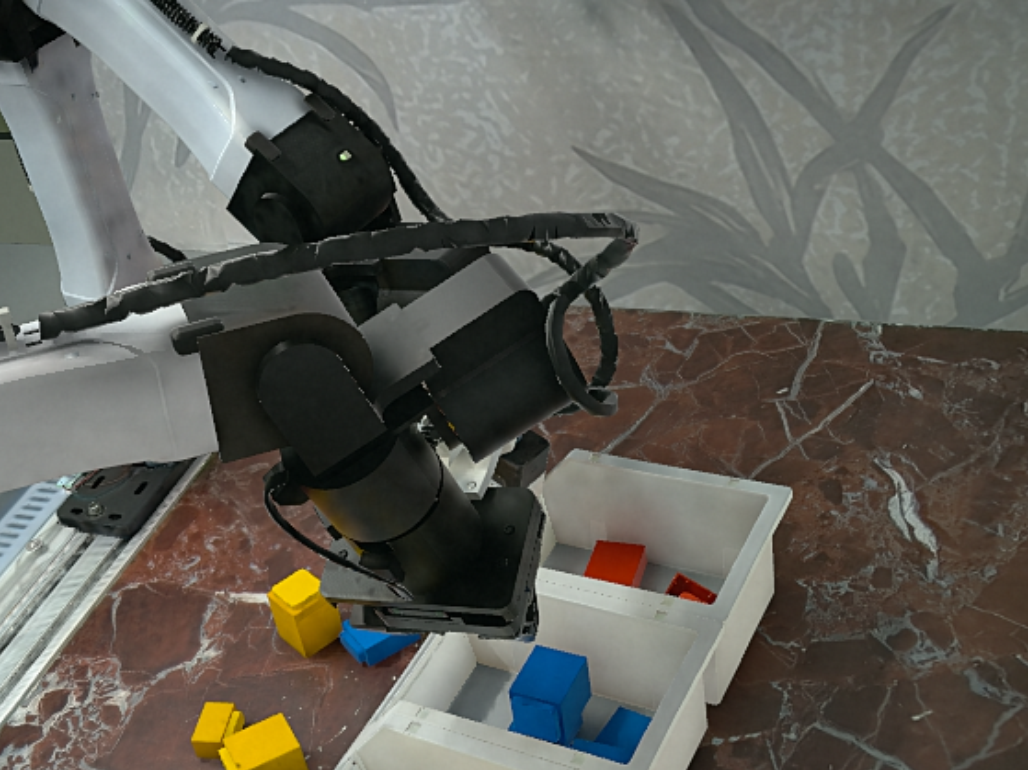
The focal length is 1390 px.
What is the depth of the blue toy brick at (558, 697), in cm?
83.4
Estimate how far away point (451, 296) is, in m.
0.587
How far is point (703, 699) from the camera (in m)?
0.779
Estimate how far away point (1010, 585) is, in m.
0.839
